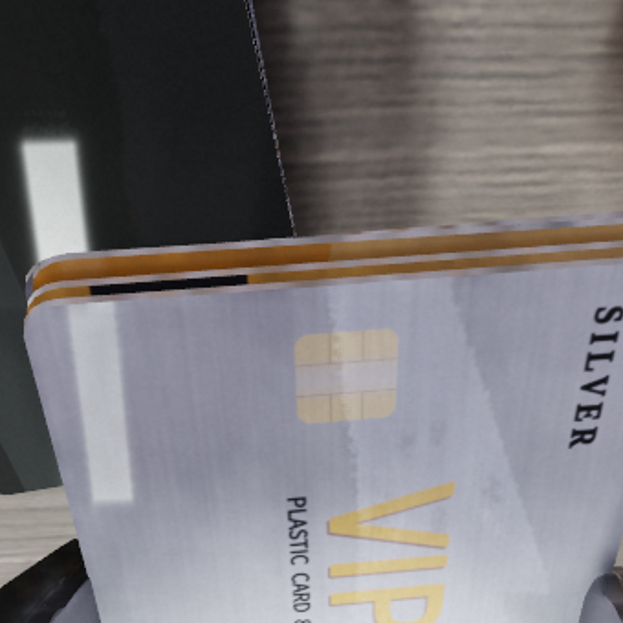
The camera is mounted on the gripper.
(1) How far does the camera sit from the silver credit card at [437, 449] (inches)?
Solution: ~4.7 in.
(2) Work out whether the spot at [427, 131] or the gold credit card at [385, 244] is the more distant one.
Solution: The spot at [427, 131].
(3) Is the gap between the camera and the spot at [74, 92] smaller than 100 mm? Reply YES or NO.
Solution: NO.
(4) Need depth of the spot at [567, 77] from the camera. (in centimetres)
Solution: ~16.8 cm.
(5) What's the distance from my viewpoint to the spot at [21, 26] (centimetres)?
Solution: ~14.7 cm.
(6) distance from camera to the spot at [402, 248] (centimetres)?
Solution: ~10.6 cm.
